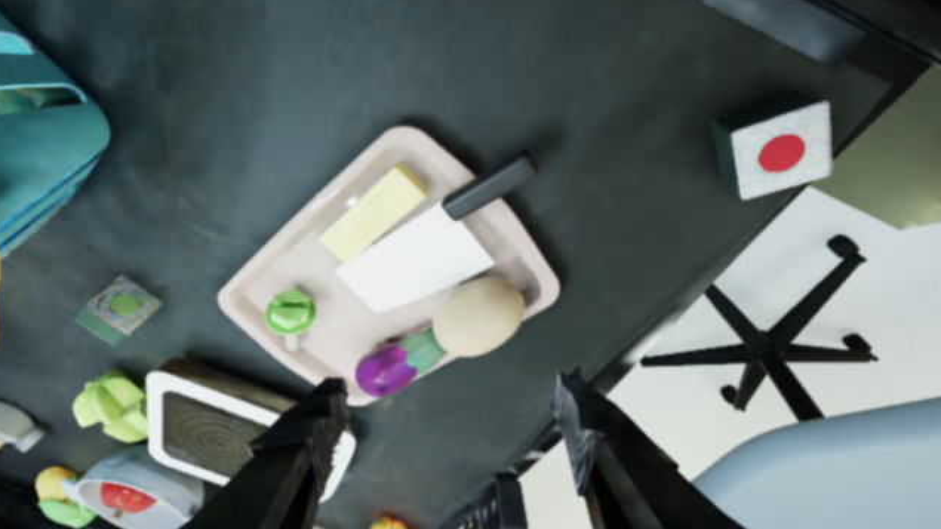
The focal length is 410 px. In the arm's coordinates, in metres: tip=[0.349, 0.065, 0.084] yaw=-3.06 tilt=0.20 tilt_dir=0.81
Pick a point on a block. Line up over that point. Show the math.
Block: pixel (780, 151)
Where the gripper would land: (479, 205)
Offset right in the picture: about 0.137 m
Offset up in the picture: about 0.044 m
Picture right, in the arm's axes = (cos(yaw), sin(yaw)) = (cos(-3.06), sin(-3.06)) = (-0.997, -0.082)
Picture up, in the arm's axes = (-sin(yaw), cos(yaw)) = (0.082, -0.997)
Move = offset right * picture right + offset up * picture up = 0.137 * (-0.997, -0.082) + 0.044 * (0.082, -0.997) = (-0.133, -0.055) m
Target = tip + move = (0.349, 0.065) + (-0.133, -0.055) = (0.216, 0.010) m
Length of the move = sqrt((-0.133)^2 + (-0.055)^2) = 0.144 m
Already lined up (within 0.02 m)? 0.144 >= 0.02, so no
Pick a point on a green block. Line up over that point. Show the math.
Green block: pixel (98, 316)
Where the gripper would land: (479, 205)
Offset right in the picture: about -0.270 m
Offset up in the picture: about -0.098 m
Picture right, in the arm's axes = (cos(yaw), sin(yaw)) = (cos(-3.06), sin(-3.06)) = (-0.997, -0.082)
Picture up, in the arm's axes = (-sin(yaw), cos(yaw)) = (0.082, -0.997)
Move = offset right * picture right + offset up * picture up = -0.270 * (-0.997, -0.082) + (-0.098) * (0.082, -0.997) = (0.261, 0.120) m
Target = tip + move = (0.349, 0.065) + (0.261, 0.120) = (0.610, 0.185) m
Length of the move = sqrt(0.261^2 + 0.120^2) = 0.287 m
Already lined up (within 0.02 m)? 0.287 >= 0.02, so no
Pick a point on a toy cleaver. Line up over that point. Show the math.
Toy cleaver: pixel (424, 265)
Where the gripper would land: (479, 205)
Offset right in the picture: about -0.033 m
Offset up in the picture: about -0.045 m
Picture right, in the arm's axes = (cos(yaw), sin(yaw)) = (cos(-3.06), sin(-3.06)) = (-0.997, -0.082)
Picture up, in the arm's axes = (-sin(yaw), cos(yaw)) = (0.082, -0.997)
Move = offset right * picture right + offset up * picture up = -0.033 * (-0.997, -0.082) + (-0.045) * (0.082, -0.997) = (0.029, 0.048) m
Target = tip + move = (0.349, 0.065) + (0.029, 0.048) = (0.378, 0.113) m
Length of the move = sqrt(0.029^2 + 0.048^2) = 0.056 m
Already lined up (within 0.02 m)? 0.056 >= 0.02, so no
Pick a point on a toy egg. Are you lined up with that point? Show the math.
Toy egg: pixel (488, 323)
Where the gripper would land: (479, 205)
Offset right in the picture: about 0.011 m
Offset up in the picture: about -0.059 m
Picture right, in the arm's axes = (cos(yaw), sin(yaw)) = (cos(-3.06), sin(-3.06)) = (-0.997, -0.082)
Picture up, in the arm's axes = (-sin(yaw), cos(yaw)) = (0.082, -0.997)
Move = offset right * picture right + offset up * picture up = 0.011 * (-0.997, -0.082) + (-0.059) * (0.082, -0.997) = (-0.016, 0.058) m
Target = tip + move = (0.349, 0.065) + (-0.016, 0.058) = (0.333, 0.123) m
Length of the move = sqrt((-0.016)^2 + 0.058^2) = 0.060 m
Lined up (within 0.02 m)? 0.060 >= 0.02, so no
